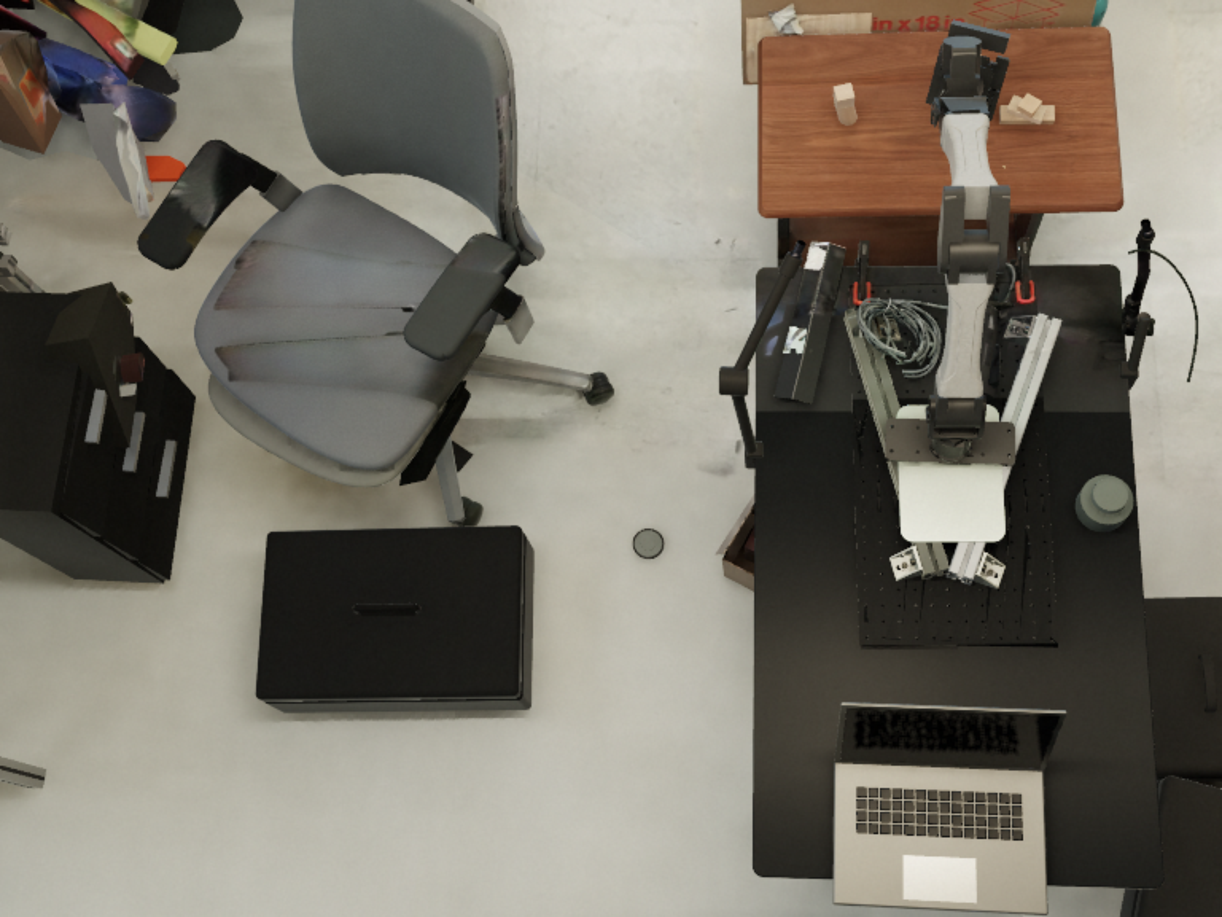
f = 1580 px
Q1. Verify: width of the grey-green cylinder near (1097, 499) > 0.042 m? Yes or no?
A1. Yes.

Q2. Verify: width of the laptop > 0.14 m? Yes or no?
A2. Yes.

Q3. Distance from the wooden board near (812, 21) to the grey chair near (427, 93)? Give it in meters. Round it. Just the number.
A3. 0.7

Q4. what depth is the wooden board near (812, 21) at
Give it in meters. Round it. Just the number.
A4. 2.8

